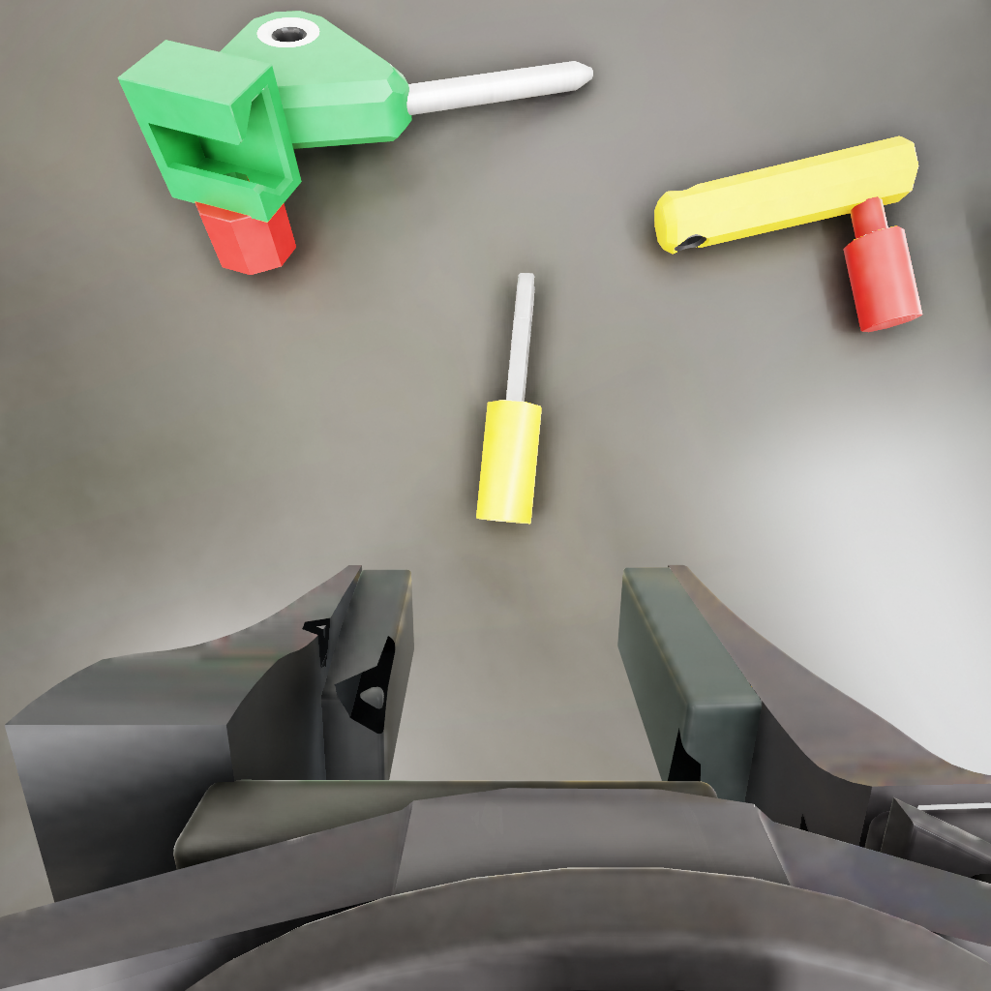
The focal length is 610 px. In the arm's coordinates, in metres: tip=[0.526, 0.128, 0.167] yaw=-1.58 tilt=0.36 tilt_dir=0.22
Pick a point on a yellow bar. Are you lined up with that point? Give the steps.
Yellow bar: pixel (866, 189)
Going straight down, the gripper lands at: (528, 572)
Error right in the picture ≈ 0.102 m
Error up in the picture ≈ 0.117 m
Picture right, in the arm's axes = (cos(yaw), sin(yaw)) = (cos(-1.58), sin(-1.58)) = (-0.009, -1.000)
Picture up, in the arm's axes = (-sin(yaw), cos(yaw)) = (1.000, -0.009)
Move = error right × picture right + error up × picture up = 0.102 × (-0.009, -1.000) + 0.117 × (1.000, -0.009) = (0.116, -0.103) m
Goal = tip + move = (0.526, 0.128) + (0.116, -0.103) = (0.642, 0.025) m
Distance to move = √(0.116² + (-0.103)²) = 0.155 m
Lined up (within 0.02 m)? 0.155 ≥ 0.02, so no
